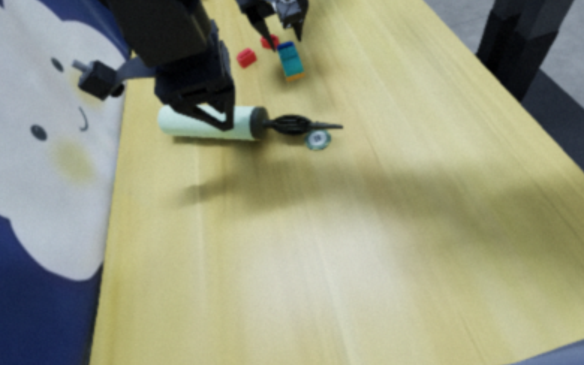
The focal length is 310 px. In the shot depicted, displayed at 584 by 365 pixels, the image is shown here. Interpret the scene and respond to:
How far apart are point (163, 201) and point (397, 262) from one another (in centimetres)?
32.6

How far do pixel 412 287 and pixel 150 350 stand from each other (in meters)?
0.289

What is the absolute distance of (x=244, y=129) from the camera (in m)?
0.442

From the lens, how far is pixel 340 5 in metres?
0.612

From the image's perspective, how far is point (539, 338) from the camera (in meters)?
0.270

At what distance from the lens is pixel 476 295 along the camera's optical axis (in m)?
0.300

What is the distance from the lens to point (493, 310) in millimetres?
290

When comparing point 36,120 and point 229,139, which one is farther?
point 229,139

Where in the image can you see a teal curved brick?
(289, 53)

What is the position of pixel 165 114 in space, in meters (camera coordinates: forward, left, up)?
(0.482, 0.187, 0.104)

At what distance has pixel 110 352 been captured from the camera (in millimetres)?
368

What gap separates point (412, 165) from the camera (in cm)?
39.1

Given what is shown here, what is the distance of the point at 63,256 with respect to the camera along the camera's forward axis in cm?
37.4

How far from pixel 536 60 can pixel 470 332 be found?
73.8cm

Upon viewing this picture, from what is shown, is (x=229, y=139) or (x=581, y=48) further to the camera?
(x=581, y=48)

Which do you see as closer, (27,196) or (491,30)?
(27,196)

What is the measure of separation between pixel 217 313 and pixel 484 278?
289 millimetres

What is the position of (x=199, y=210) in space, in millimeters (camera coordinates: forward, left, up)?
(435, 122, -36)
